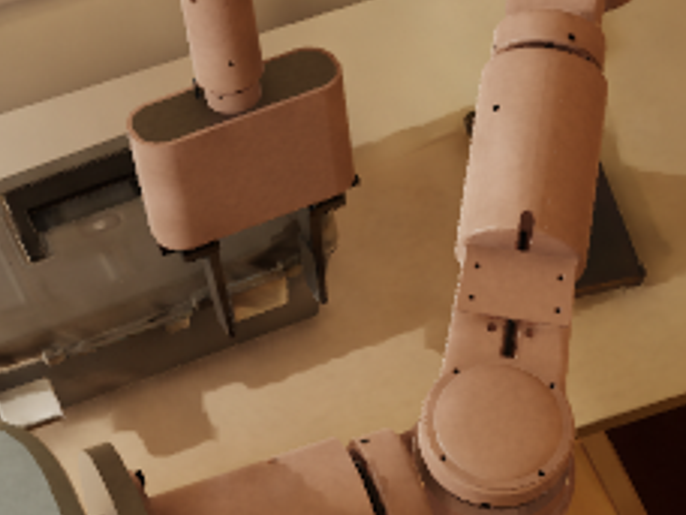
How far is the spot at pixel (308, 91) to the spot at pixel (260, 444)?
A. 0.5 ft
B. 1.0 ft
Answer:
B.
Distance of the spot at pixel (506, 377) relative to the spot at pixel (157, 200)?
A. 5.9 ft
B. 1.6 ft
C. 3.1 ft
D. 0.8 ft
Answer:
B.
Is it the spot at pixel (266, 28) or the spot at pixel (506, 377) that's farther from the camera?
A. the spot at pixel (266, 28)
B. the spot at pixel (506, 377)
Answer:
A.
